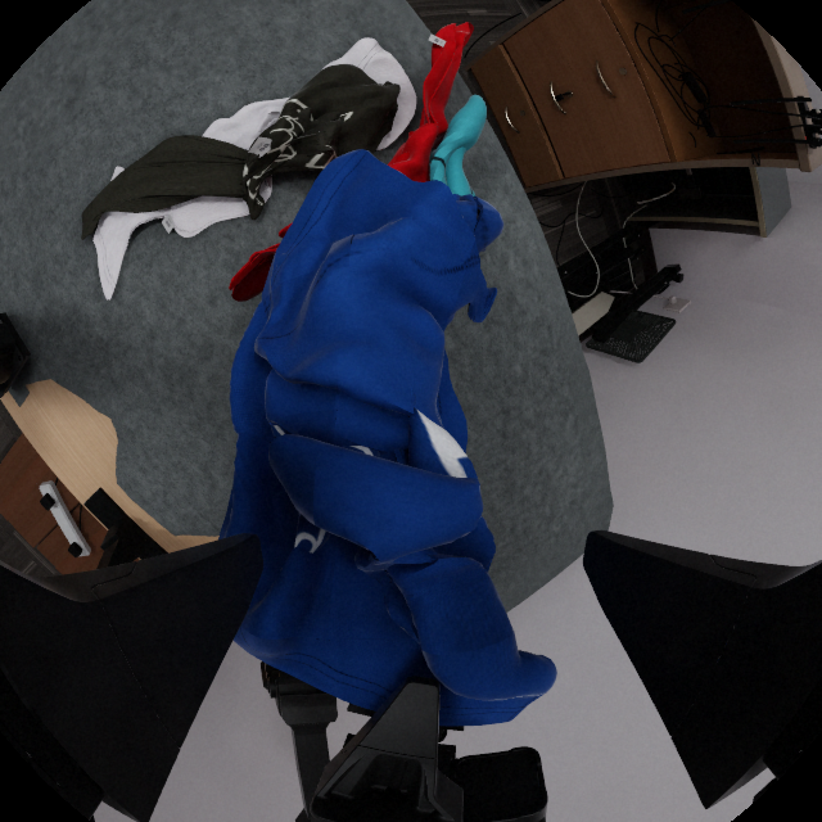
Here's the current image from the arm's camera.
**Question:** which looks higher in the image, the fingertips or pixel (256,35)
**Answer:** pixel (256,35)

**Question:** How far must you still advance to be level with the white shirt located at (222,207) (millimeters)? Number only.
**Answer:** 186

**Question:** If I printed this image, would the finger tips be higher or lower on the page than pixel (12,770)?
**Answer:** higher

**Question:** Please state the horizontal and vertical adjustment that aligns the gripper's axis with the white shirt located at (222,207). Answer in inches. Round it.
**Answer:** left by 7 and up by 8

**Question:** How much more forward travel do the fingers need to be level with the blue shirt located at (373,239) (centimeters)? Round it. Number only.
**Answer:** 6

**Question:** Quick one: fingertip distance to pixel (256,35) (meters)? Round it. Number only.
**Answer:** 0.44

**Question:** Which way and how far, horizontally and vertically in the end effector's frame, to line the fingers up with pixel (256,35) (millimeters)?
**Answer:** left by 155 and up by 392

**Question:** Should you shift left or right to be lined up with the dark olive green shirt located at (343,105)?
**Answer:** left

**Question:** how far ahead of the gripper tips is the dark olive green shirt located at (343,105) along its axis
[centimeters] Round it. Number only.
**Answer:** 17

